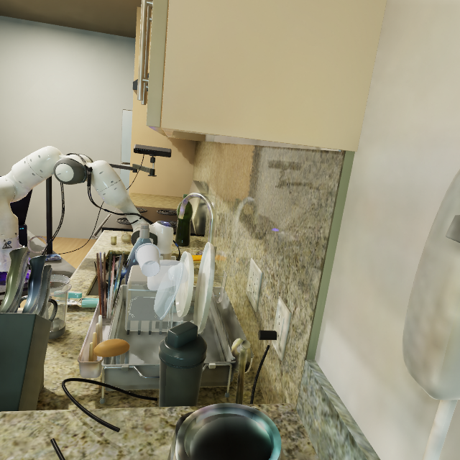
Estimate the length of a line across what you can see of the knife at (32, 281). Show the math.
True span ≈ 11.4 cm
Edges: (26, 313), (38, 255)
Span in the image = √((38 − 26)² + (313 − 255)²) = 59 px
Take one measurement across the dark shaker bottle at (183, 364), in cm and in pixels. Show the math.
True span ≈ 8.1 cm
Edges: (159, 364), (203, 364)
Span in the image = 203 − 159 = 44 px
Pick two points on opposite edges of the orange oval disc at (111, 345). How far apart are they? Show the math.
True span ≈ 3.9 cm
Edges: (110, 339), (113, 356)
Span in the image = √((113 − 110)² + (356 − 339)²) = 17 px
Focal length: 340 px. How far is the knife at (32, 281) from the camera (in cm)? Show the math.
Distance from the camera = focal length × true span / span in the image = 340 × 11.4 / 59 = 65.7 cm
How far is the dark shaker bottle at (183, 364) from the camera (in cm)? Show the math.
Distance from the camera = focal length × true span / span in the image = 340 × 8.1 / 44 = 62.6 cm
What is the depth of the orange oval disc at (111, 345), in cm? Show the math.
Distance from the camera = focal length × true span / span in the image = 340 × 3.9 / 17 = 78.0 cm
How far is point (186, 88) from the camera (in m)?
0.459
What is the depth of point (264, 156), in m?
0.956
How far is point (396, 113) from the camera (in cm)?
43.8
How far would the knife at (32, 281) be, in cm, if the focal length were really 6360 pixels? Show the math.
Distance from the camera = focal length × true span / span in the image = 6360 × 11.4 / 59 = 1228.9 cm
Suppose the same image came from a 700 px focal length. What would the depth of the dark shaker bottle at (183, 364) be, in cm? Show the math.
Distance from the camera = focal length × true span / span in the image = 700 × 8.1 / 44 = 128.9 cm
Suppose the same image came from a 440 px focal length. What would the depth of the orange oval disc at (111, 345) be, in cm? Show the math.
Distance from the camera = focal length × true span / span in the image = 440 × 3.9 / 17 = 100.9 cm
